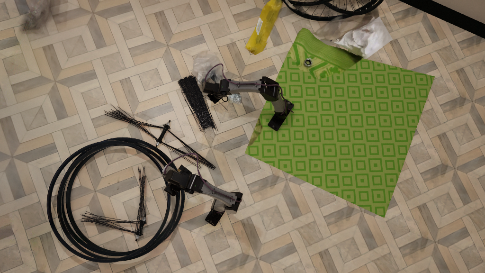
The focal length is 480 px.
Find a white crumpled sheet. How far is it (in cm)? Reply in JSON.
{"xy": [377, 35], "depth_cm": 306.0}
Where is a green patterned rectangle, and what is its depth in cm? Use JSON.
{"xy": [325, 131], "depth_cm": 285.2}
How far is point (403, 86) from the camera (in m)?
2.997
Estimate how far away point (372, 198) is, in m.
2.788
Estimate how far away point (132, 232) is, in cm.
252.9
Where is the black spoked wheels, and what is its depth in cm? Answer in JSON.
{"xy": [358, 12], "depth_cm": 291.3}
